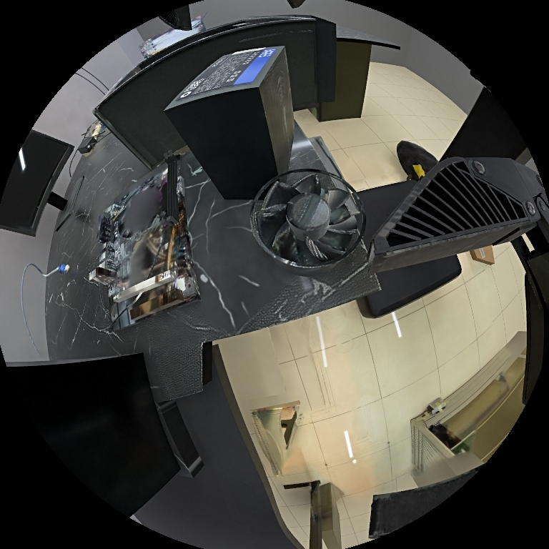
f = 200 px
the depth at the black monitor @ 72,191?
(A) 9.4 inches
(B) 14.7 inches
B

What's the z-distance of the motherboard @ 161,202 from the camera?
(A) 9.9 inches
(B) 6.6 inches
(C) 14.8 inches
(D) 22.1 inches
A

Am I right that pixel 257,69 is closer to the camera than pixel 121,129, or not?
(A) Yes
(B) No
A

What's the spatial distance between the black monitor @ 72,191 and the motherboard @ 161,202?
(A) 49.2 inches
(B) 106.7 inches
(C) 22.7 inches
C

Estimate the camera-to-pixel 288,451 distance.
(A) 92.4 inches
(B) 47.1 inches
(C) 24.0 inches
C

